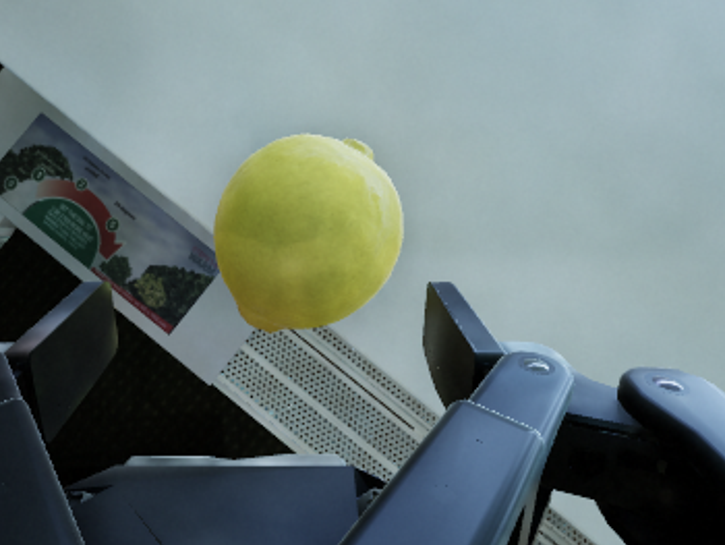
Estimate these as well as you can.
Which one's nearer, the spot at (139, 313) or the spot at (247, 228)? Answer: the spot at (247, 228)
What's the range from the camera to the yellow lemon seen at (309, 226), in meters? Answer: 0.134 m
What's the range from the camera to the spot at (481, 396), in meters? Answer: 0.075 m
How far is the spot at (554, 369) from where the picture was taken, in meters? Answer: 0.084 m
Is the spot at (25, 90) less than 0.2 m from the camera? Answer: nope
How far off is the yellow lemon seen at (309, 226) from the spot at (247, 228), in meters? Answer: 0.020 m
